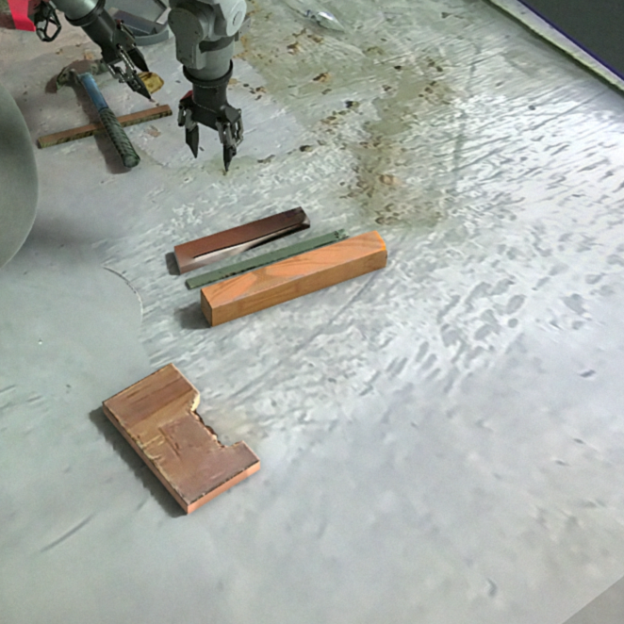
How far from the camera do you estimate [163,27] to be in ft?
8.686

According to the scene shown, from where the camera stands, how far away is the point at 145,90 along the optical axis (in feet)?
7.886

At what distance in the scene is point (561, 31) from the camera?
267.3 cm

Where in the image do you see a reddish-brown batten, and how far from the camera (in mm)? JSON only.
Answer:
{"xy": [239, 239], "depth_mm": 2313}

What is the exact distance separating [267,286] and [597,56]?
2.764ft

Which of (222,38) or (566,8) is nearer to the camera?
(222,38)

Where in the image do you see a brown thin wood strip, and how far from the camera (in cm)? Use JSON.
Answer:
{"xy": [58, 136], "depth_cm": 246.2}

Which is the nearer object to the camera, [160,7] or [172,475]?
[172,475]

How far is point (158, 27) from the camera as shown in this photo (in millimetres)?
2635

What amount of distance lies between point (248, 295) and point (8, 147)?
1.376 ft

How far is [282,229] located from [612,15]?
77.0cm

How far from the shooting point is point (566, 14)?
2.665 meters

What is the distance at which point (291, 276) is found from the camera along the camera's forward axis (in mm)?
2226

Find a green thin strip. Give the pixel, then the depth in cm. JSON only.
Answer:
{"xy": [320, 241], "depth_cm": 233.5}

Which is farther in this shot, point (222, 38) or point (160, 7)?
point (160, 7)

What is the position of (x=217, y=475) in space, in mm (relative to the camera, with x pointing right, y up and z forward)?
(-133, -230, 2016)

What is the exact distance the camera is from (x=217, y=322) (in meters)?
2.214

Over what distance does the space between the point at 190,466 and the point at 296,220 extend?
510mm

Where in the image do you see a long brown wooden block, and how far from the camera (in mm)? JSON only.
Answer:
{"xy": [241, 291], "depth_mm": 2204}

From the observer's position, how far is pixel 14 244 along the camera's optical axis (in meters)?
2.191

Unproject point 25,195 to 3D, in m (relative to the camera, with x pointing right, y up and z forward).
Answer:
(-0.433, 0.176, 2.172)
